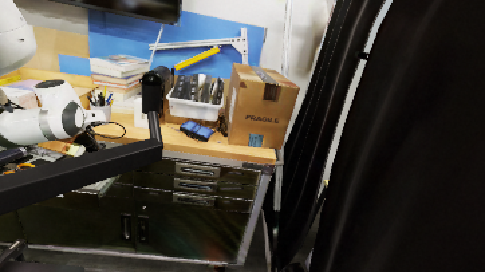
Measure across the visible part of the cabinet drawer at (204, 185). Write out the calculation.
Real span ~ 57.4 cm
Endpoints: (132, 177), (255, 192)
Span in the image = sqrt((255 - 132)**2 + (192 - 177)**2) = 124 px
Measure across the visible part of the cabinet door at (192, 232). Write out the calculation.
Real span ~ 57.0 cm
Endpoints: (135, 226), (242, 238)
Span in the image = sqrt((242 - 135)**2 + (238 - 226)**2) = 108 px
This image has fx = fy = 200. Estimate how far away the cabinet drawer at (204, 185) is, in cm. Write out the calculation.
Depth = focal length * real span / span in the image = 200 * 57.4 / 124 = 92.6 cm
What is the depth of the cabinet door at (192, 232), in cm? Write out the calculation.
Depth = focal length * real span / span in the image = 200 * 57.0 / 108 = 105.6 cm
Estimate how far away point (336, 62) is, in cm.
104.5
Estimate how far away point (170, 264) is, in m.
1.30
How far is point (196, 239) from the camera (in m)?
1.10
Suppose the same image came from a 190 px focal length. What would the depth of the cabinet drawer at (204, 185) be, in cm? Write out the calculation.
Depth = focal length * real span / span in the image = 190 * 57.4 / 124 = 88.0 cm
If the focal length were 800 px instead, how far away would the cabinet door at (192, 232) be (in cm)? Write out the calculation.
Depth = focal length * real span / span in the image = 800 * 57.0 / 108 = 422.2 cm
